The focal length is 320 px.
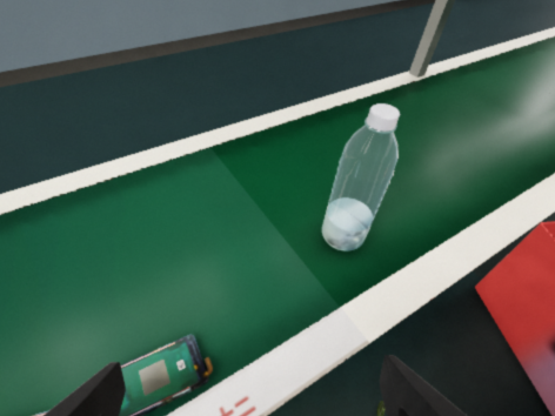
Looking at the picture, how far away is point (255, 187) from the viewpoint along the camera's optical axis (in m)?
0.558

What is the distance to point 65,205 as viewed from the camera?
0.501 meters

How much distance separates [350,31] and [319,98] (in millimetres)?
505

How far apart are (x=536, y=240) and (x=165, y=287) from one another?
0.435 metres

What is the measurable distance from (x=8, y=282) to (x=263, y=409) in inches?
14.46

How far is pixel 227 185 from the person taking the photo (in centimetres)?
55.7

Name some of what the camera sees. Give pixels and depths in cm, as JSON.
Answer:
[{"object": "clear plastic bottle", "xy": [368, 172], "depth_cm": 36.1}, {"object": "green circuit board", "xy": [153, 382], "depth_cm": 32.6}]

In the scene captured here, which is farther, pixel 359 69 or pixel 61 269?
pixel 359 69

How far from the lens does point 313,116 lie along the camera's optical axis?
72.7 centimetres

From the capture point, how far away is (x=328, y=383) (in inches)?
13.87

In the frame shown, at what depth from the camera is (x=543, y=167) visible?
0.646 meters

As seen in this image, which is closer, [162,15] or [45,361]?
[162,15]

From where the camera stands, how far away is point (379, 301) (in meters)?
0.422

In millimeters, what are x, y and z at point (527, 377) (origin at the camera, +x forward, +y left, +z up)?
(374, -280, -192)

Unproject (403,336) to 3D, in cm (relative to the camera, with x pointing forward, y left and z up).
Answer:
(39.5, -15.3, -15.7)

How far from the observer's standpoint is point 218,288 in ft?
1.379

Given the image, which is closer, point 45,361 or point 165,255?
point 45,361

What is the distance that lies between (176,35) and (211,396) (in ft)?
1.157
